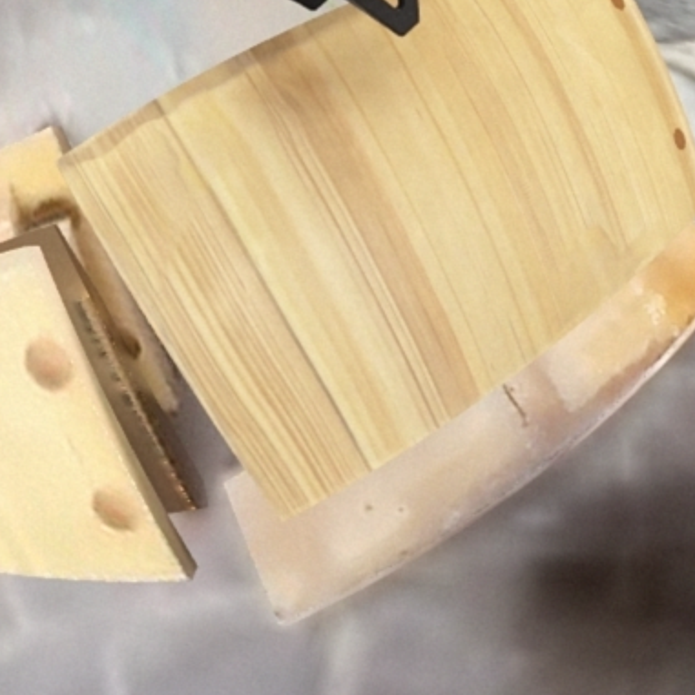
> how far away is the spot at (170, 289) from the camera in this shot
Estimated at 251 millimetres.
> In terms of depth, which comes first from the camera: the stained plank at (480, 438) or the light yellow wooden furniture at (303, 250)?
The light yellow wooden furniture is in front.
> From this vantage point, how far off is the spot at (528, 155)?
I'd estimate 294 millimetres.
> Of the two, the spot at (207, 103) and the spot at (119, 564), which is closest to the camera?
The spot at (207, 103) is the nearer one.
